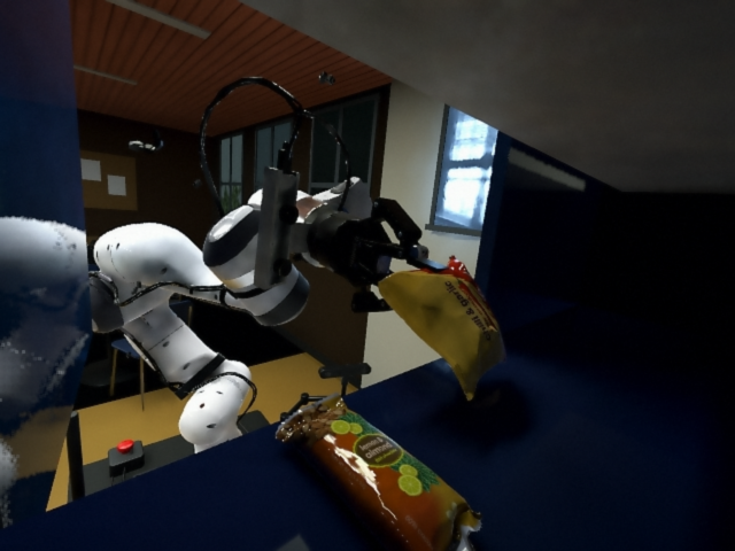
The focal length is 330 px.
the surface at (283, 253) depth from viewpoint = 37.4 centimetres.
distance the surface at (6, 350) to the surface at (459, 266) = 32.0 centimetres.
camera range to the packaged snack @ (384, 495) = 15.3 centimetres.
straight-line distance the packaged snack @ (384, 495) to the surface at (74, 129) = 55.1 centimetres.
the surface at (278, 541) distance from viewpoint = 15.2 centimetres.
